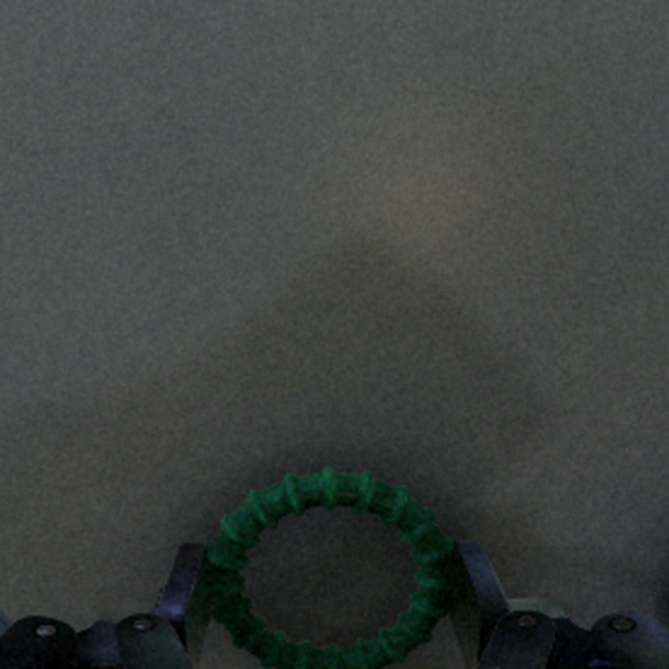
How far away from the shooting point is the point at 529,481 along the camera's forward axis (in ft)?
0.651

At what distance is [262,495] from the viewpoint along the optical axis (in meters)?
0.176

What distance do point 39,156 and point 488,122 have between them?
4.58 inches

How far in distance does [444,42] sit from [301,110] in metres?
0.040

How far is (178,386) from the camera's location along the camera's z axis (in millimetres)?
190

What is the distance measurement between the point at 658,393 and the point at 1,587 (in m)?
0.200

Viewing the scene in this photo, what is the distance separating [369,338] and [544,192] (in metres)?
0.058

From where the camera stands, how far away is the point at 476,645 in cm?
15.1

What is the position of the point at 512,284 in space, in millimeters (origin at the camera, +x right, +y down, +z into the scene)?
(46, -12, 186)

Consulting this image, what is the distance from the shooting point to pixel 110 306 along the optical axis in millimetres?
185

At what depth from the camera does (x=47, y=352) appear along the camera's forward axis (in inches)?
7.37

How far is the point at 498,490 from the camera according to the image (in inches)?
7.82

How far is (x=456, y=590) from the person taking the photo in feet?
0.574

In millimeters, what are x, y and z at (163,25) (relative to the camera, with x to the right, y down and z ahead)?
(-44, -77, 170)
